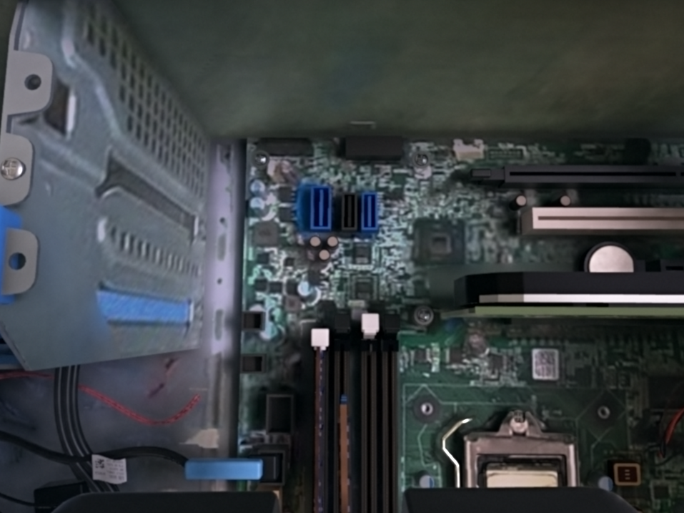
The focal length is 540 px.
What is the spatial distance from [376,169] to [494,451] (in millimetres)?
131

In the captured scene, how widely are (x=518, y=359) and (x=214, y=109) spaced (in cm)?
16.7

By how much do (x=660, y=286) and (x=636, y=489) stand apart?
0.354 feet

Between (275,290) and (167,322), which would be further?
(275,290)

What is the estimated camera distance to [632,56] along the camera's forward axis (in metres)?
0.180

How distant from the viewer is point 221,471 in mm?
213

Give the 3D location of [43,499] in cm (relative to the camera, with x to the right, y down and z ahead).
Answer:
(-11.7, 9.5, 21.4)

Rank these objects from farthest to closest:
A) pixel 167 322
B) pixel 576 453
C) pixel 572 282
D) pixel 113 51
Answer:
pixel 576 453 > pixel 167 322 > pixel 572 282 > pixel 113 51

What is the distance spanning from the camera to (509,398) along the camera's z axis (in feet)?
0.770

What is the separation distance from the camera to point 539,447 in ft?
0.738

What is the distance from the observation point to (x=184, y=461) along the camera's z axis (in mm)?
215

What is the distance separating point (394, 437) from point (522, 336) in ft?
0.231

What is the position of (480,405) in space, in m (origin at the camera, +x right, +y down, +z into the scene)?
(0.059, 0.064, 0.234)

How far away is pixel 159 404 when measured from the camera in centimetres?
24.4

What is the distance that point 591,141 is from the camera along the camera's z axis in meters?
0.249

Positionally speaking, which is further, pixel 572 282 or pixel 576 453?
pixel 576 453

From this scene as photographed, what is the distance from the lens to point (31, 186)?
103 millimetres
